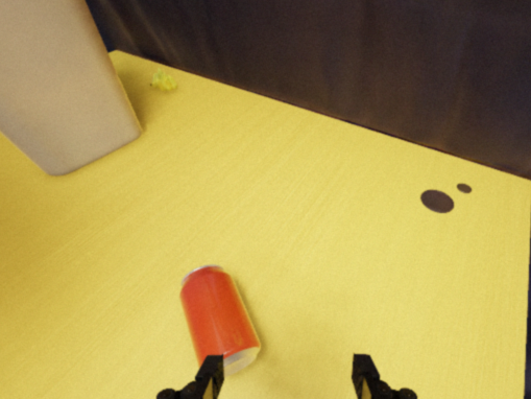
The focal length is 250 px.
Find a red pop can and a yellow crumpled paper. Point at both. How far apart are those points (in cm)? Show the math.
Red pop can: pixel (211, 286), depth ≈ 28.2 cm
Yellow crumpled paper: pixel (166, 84), depth ≈ 65.2 cm
Difference in the image plane ≈ 50.5 cm
Depth difference = 65.2 - 28.2 = 37.0 cm
Straight-line distance = √(difference in the image plane² + depth difference²) = √(50.5² + 37.0²) = 62.6 cm
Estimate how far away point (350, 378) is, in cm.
28.7
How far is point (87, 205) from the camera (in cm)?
43.5
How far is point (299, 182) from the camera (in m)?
0.476
